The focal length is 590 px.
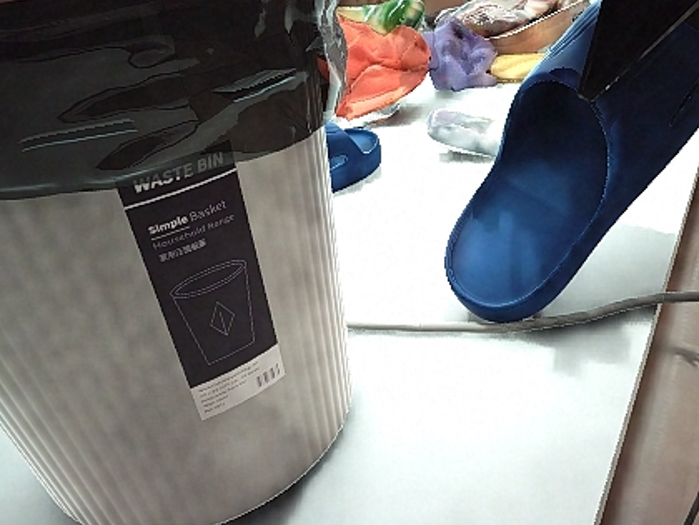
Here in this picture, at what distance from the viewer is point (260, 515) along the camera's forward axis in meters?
0.307

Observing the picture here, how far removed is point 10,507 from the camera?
13.35 inches

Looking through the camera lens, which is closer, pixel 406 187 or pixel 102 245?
pixel 102 245

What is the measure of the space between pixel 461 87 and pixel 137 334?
2.708ft

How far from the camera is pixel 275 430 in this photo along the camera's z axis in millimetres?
289

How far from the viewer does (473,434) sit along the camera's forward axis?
1.090 ft

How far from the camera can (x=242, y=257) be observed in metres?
0.239

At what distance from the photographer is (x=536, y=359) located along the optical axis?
378 mm

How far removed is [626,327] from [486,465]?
0.501ft

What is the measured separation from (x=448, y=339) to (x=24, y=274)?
275mm

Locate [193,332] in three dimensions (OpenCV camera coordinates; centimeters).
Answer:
(-6.2, 2.8, 24.0)

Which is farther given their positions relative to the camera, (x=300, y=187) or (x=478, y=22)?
(x=478, y=22)

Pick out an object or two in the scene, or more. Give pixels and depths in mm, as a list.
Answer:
- purple cloth [460,45]: 947 mm
- black garbage bag [165,105]: 181 mm

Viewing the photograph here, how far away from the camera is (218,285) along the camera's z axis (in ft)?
0.778

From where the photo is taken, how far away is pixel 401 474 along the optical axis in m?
0.316

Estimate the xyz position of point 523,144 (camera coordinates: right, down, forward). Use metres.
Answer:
(0.126, -0.085, 0.429)

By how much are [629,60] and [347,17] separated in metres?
0.634
